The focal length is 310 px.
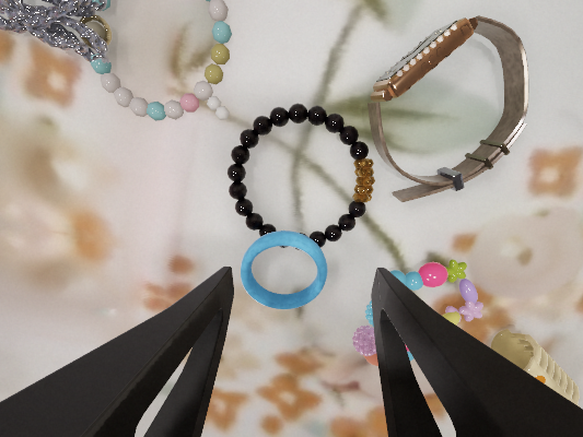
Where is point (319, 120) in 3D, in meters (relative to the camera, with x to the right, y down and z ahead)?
(0.011, -0.039, 0.121)

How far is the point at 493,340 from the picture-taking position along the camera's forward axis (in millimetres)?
150

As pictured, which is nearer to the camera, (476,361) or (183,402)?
(476,361)

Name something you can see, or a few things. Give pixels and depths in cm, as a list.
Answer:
- blue ring (284, 299): 14.5 cm
- black bead bracelet (318, 113): 11.9 cm
- colourful chunky bead bracelet (429, 270): 13.4 cm
- silver chain necklace (24, 15): 11.3 cm
- pastel bead bracelet (154, 108): 12.3 cm

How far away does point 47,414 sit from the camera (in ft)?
0.154

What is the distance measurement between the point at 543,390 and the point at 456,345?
1.5 centimetres

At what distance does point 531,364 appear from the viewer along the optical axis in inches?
5.03

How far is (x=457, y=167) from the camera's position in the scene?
0.126 meters

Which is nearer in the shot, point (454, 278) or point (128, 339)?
point (128, 339)

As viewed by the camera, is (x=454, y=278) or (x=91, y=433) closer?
(x=91, y=433)

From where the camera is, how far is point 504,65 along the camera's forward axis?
11.3cm

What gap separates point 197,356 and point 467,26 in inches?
5.36

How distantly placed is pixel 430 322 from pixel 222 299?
6.3cm

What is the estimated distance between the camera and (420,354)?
0.222 feet

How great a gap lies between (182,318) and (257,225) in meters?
0.064

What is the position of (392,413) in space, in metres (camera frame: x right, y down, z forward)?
(0.029, 0.056, 0.085)

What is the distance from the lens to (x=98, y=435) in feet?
0.153

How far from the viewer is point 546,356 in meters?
0.132
